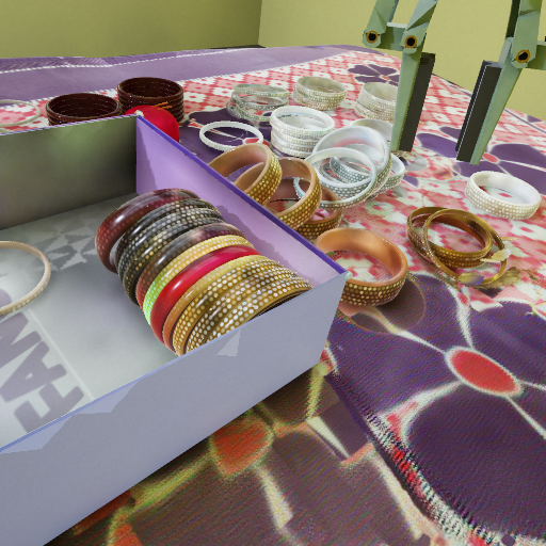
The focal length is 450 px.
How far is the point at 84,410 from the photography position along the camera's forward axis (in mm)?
138

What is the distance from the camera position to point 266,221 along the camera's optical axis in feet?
0.784

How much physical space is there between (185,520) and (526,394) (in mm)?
191

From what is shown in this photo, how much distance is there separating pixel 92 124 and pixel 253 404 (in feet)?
0.686

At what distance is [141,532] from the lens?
0.574 feet

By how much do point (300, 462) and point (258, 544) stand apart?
3.9cm

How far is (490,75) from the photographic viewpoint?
0.229 metres

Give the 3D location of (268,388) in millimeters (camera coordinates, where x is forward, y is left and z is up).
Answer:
(223, 2, -57)

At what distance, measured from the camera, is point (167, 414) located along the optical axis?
0.173 meters

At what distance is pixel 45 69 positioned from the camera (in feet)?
1.785

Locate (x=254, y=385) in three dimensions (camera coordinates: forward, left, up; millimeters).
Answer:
(210, 9, -52)

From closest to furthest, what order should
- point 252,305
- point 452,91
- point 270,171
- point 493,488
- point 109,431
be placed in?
1. point 109,431
2. point 252,305
3. point 493,488
4. point 270,171
5. point 452,91

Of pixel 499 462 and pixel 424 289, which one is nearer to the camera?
pixel 499 462

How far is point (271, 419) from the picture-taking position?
0.722 feet

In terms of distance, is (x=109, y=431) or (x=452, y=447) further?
(x=452, y=447)

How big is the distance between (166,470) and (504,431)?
0.548 feet

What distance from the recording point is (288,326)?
0.653ft
